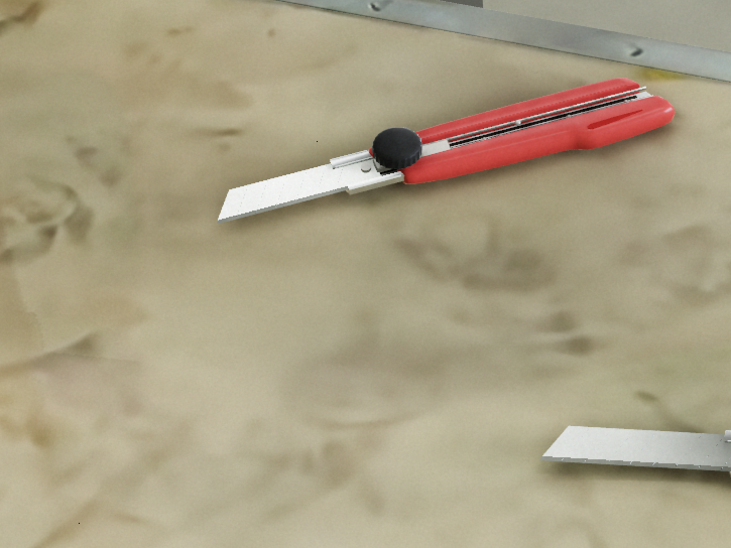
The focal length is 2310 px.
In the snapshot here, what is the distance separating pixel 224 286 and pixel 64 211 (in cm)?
8.9

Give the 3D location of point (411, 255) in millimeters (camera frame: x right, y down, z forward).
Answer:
(20, -8, 1005)

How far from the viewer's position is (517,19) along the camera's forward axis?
1.100 metres

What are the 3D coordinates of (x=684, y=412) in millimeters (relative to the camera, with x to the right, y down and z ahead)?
(130, 56, 936)

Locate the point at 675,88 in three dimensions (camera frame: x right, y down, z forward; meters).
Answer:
(0.142, -0.086, 1.062)

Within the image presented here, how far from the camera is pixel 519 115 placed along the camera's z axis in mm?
1040

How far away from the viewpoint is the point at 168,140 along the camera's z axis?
3.488 ft

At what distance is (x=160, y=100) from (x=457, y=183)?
0.492 feet

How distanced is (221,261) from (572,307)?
0.155 meters

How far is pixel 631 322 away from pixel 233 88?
23.3 centimetres

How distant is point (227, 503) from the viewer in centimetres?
92.3

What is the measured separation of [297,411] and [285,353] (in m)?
0.032

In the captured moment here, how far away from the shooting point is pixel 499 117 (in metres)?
1.038

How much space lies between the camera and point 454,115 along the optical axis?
1060 mm

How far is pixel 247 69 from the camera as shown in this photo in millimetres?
1091

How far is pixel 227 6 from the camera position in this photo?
3.678ft

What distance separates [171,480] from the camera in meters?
0.933
